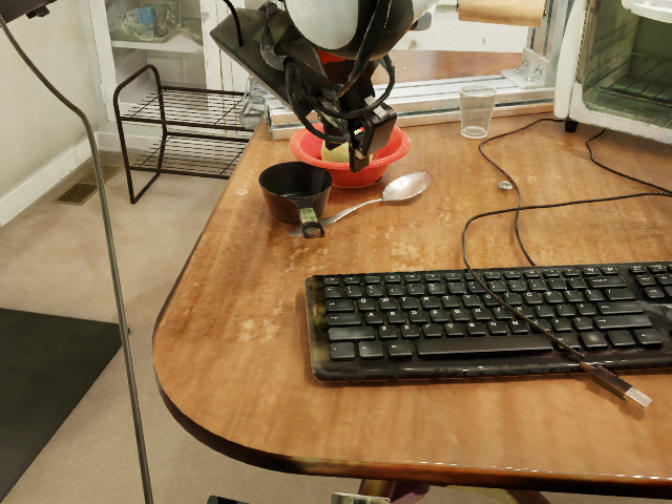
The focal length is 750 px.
In camera coordinates, the small clear cup located at (470, 111) has a depth of 102.2 cm.
The depth of the black measuring cup located at (312, 184) is 88.8 cm.
Straight-line distance, the shoe rack located at (134, 76) to the small clear cup located at (470, 111): 167.7 cm.
The direct distance between the silver spoon located at (395, 191) and the black measuring cup located at (312, 184) works out to 10.0 cm.
